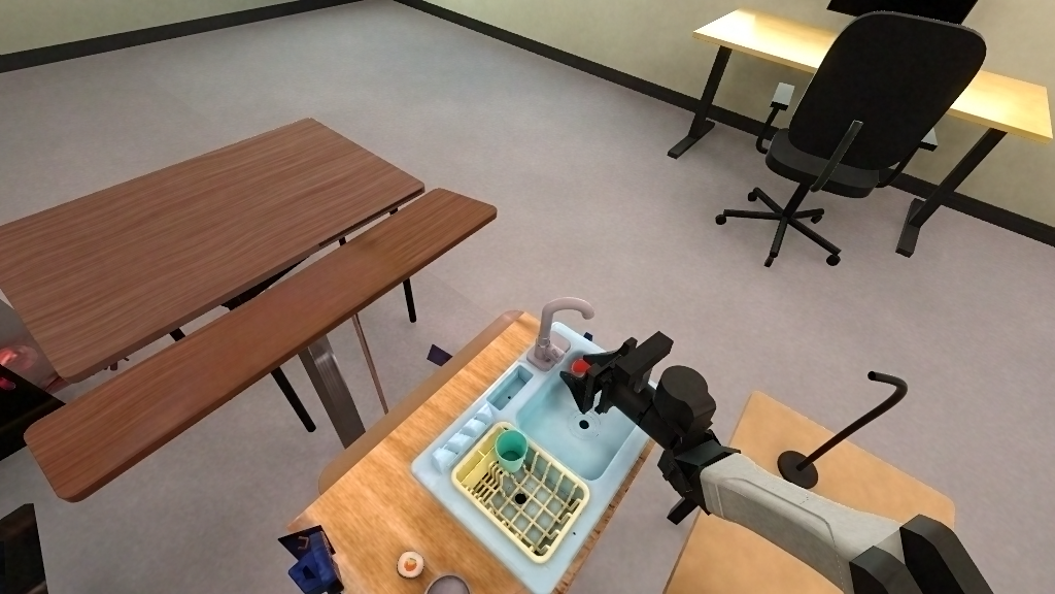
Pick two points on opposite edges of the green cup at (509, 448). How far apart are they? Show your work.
Real size ≈ 6.1 cm
Edge pixels: (502, 467), (517, 431)
Size in pixels = √((517 - 502)² + (467 - 431)²) = 39 px
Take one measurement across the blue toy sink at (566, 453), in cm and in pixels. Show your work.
Real size ≈ 26.6 cm
Edge pixels: (489, 387), (614, 494)
Size in pixels = √((614 - 489)² + (494 - 387)²) = 165 px
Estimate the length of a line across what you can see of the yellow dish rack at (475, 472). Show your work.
Real size ≈ 18.4 cm
Edge pixels: (476, 445), (567, 531)
Size in pixels = √((567 - 476)² + (531 - 445)²) = 125 px
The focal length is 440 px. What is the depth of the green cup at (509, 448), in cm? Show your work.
Depth = focal length × real size / size in pixels = 440 × 6.1 / 39 = 68.8 cm
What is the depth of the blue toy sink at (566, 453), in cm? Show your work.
Depth = focal length × real size / size in pixels = 440 × 26.6 / 165 = 70.9 cm
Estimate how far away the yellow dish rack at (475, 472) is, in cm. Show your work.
Depth = focal length × real size / size in pixels = 440 × 18.4 / 125 = 64.8 cm
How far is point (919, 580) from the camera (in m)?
0.362
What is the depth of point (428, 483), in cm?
66.4
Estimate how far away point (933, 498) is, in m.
0.823
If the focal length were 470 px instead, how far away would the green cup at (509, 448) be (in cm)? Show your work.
Depth = focal length × real size / size in pixels = 470 × 6.1 / 39 = 73.5 cm
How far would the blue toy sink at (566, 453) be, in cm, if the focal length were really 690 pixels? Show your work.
Depth = focal length × real size / size in pixels = 690 × 26.6 / 165 = 111.2 cm
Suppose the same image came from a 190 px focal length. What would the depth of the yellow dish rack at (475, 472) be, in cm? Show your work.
Depth = focal length × real size / size in pixels = 190 × 18.4 / 125 = 28.0 cm
